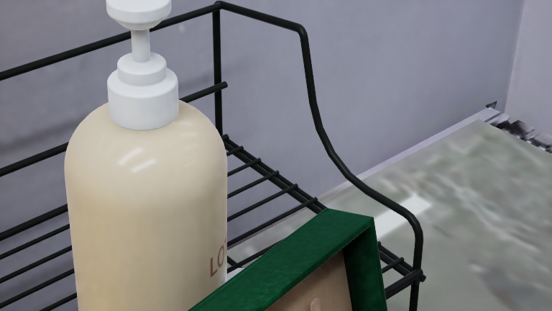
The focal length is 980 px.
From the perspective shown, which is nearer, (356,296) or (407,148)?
(356,296)

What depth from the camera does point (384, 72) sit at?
88.1 cm

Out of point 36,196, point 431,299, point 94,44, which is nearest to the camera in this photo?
point 94,44

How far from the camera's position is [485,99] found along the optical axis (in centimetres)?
102.9

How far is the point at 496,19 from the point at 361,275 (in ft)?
1.822

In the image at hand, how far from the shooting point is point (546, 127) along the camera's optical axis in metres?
1.034

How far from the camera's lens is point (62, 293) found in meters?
0.716

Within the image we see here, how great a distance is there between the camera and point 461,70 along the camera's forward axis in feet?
3.186

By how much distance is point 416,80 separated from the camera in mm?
923

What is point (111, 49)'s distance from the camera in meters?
0.652

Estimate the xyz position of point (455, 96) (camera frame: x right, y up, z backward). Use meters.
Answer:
(0.181, 0.060, -0.983)

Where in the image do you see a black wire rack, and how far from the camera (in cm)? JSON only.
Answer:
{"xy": [414, 272], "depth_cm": 55.7}

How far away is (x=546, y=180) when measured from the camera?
2.959 ft

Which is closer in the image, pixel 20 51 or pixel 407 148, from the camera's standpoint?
pixel 20 51

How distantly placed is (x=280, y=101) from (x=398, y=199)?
0.498 feet

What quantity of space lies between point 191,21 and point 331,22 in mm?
152

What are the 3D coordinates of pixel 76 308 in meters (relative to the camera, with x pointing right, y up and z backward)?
(-0.150, -0.115, -0.733)

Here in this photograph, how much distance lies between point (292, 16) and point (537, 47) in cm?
35.4
